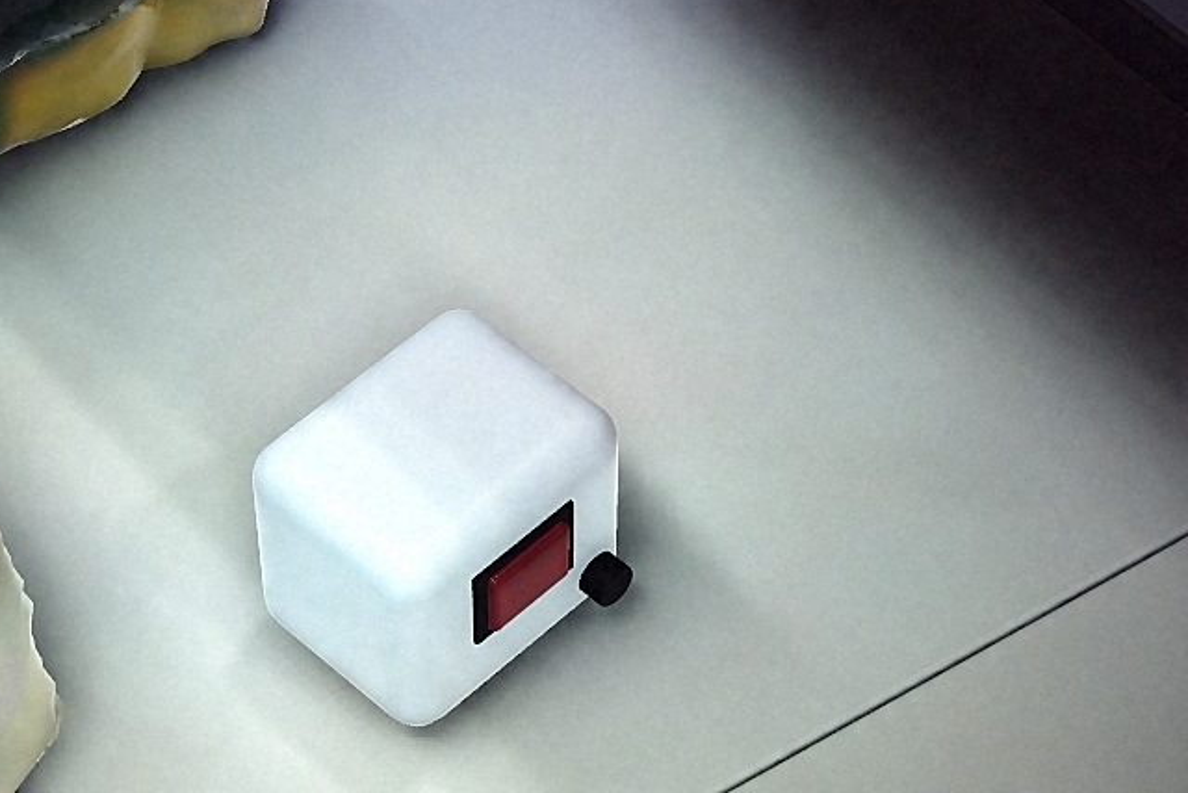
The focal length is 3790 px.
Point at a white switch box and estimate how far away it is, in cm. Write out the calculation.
Position in the image: (377, 530)
Edge pixels: (295, 635), (598, 404)
Span in the image = √((598 - 295)² + (635 - 404)²) = 381 px
Real span ≈ 5.1 cm
Depth = focal length · real span / span in the image = 3790 · 5.1 / 381 = 50.7 cm
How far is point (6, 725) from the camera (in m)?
0.479
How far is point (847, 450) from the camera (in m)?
0.525
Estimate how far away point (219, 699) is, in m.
0.500
